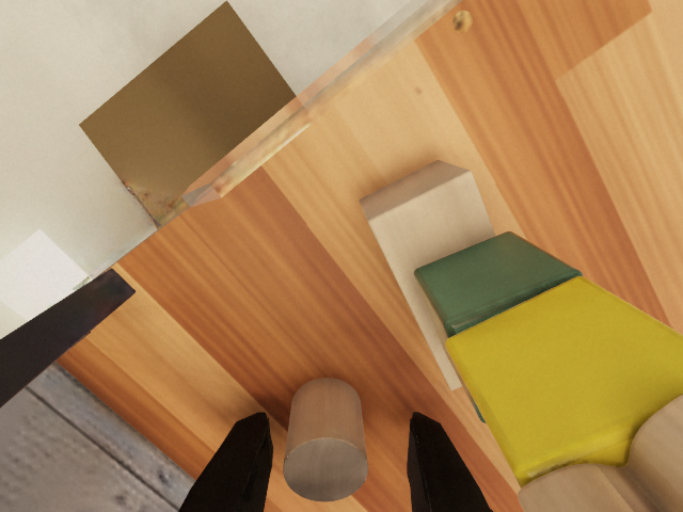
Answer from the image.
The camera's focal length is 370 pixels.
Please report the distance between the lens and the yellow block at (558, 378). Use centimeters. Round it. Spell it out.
Five centimetres.
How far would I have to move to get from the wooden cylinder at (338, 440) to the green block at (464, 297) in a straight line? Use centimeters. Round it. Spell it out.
Seven centimetres.
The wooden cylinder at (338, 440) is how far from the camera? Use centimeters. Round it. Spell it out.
Twelve centimetres.
